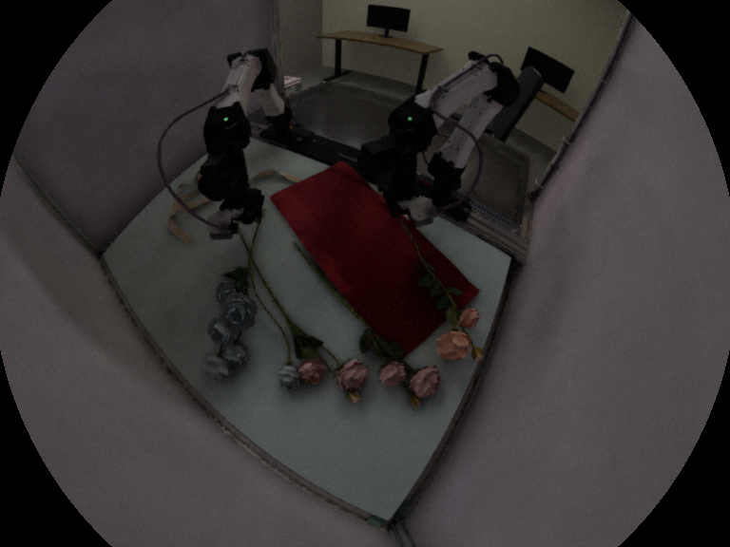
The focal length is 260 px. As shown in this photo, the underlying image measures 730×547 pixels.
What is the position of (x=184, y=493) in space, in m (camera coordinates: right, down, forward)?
(-0.199, 0.243, 0.157)

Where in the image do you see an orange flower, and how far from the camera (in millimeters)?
[451, 347], 429 millimeters

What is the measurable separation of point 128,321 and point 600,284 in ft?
3.300

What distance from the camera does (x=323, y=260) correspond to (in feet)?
1.902

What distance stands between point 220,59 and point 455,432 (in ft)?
4.598

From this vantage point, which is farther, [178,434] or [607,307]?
[178,434]

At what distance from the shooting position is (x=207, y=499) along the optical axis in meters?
0.176

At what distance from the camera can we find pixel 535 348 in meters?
0.380

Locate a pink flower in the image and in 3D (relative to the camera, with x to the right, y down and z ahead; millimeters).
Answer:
(355, 372), at (-18, 175, 430)

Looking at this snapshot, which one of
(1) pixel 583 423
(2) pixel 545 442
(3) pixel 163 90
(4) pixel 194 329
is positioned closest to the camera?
(1) pixel 583 423

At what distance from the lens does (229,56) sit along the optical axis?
37.1cm

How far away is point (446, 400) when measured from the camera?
45.6cm

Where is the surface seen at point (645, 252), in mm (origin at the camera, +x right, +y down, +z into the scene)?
(355, -27, 183)

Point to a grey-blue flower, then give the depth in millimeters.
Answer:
[228, 321], 420 millimeters

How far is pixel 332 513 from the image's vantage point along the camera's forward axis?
0.325 metres

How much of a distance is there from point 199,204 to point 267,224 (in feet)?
0.836

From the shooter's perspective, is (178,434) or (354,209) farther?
(354,209)

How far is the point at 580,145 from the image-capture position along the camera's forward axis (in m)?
0.487

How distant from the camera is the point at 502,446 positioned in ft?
0.970

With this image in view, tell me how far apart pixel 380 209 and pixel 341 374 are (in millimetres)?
436
